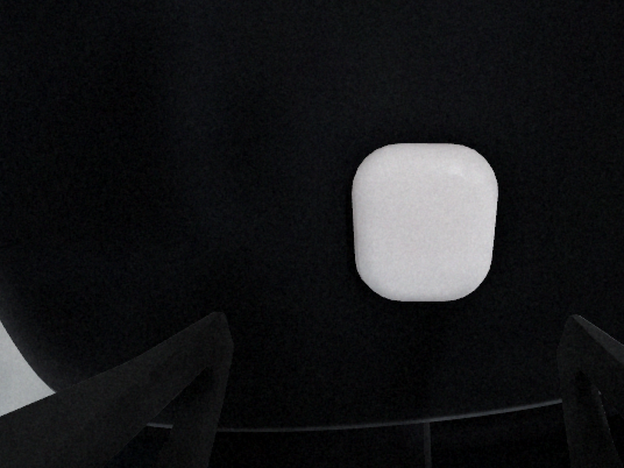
Comparing how far the small white case located at 417,250 and the surface at 61,293 are from the camera, the nearer is the small white case located at 417,250.
Along the camera's viewing axis, the surface at 43,215 is 8 in out.
The estimated distance from the surface at 45,83 to the small white case located at 417,250 is 7 in.
Depth-wise, of the surface at 495,99 and the surface at 84,69, the nearer is the surface at 495,99.
The surface at 45,83 appears at a camera distance of 7 in.
